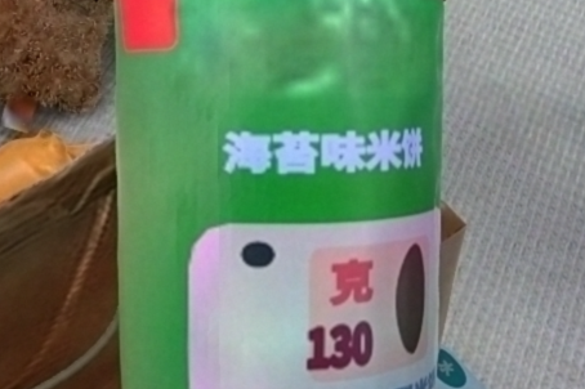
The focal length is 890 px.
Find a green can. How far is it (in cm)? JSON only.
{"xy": [237, 139], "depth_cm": 14.5}
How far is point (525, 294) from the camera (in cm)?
66.1
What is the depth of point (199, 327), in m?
0.150
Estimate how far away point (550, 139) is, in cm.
75.7
